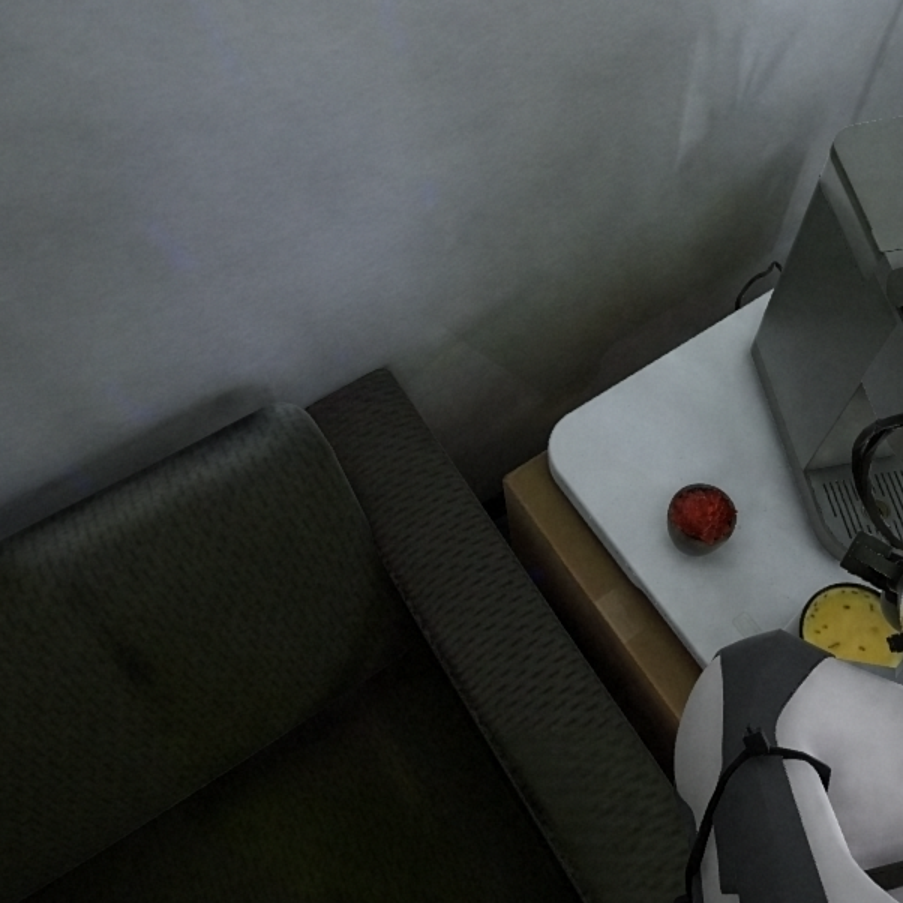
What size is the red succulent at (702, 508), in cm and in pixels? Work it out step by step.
Actual span ~ 6.6 cm
Edges: (702, 483), (702, 556)
Apparent span = 556 - 483 = 73 px
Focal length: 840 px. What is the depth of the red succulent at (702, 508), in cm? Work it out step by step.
Depth = focal length * actual span / apparent span = 840 * 6.6 / 73 = 75.9 cm
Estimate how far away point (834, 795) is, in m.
0.32
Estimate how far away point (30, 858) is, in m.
0.79
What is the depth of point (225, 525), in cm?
73.4
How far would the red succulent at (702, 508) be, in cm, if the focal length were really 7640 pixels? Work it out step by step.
Depth = focal length * actual span / apparent span = 7640 * 6.6 / 73 = 690.7 cm
